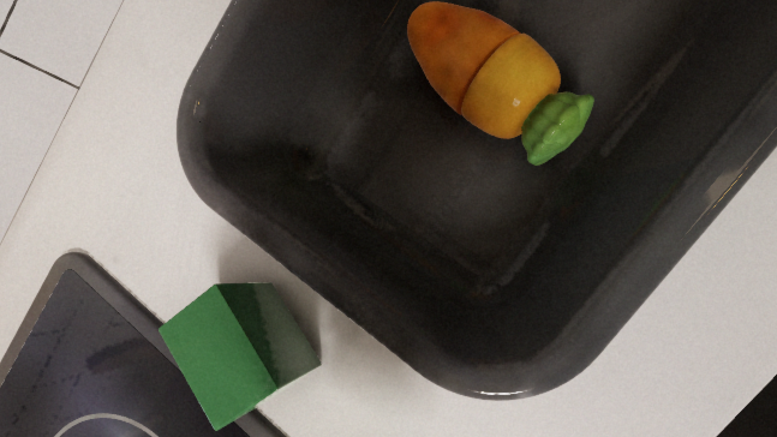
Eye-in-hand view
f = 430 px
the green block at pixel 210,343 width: 43 millimetres
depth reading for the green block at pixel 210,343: 130 millimetres
